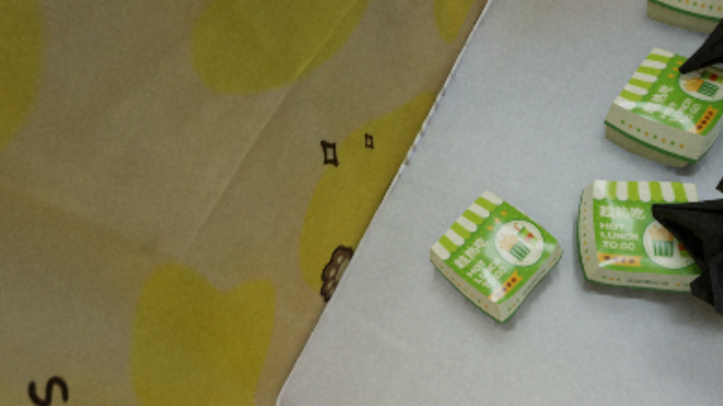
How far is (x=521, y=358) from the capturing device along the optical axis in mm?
494

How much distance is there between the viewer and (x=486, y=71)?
660 mm

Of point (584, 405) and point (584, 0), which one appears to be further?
point (584, 0)

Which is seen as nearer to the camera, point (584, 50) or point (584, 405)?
point (584, 405)

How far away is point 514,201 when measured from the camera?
0.567 metres

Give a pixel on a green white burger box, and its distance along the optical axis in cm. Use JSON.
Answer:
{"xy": [492, 269], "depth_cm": 46.8}

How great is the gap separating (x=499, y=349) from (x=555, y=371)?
2.49 inches

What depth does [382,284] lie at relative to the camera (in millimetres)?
583

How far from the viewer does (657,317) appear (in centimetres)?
46.4

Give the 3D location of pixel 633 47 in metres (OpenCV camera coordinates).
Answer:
(0.401, -0.229, 0.594)

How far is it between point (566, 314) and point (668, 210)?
16.5 cm

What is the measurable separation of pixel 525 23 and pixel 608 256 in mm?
422

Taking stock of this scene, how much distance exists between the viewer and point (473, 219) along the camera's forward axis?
1.648 ft

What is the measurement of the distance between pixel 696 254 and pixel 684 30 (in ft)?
1.248

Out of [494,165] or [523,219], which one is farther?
[494,165]

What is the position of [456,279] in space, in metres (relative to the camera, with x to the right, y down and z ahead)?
(0.113, 0.088, 0.493)

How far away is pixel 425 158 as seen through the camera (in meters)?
0.636

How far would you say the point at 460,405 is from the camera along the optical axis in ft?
1.634
